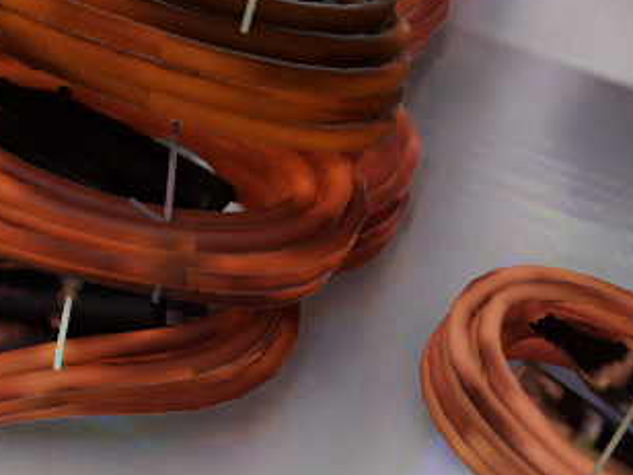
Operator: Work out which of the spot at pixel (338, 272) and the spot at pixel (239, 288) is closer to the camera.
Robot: It looks like the spot at pixel (239, 288) is nearer.
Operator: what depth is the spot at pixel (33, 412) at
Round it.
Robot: Close to 29 cm.
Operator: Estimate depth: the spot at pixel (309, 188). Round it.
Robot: 28 cm.
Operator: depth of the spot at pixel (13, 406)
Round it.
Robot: The spot at pixel (13, 406) sits about 28 cm away.
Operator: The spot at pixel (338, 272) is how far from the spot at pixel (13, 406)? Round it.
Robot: My estimate is 13 cm.
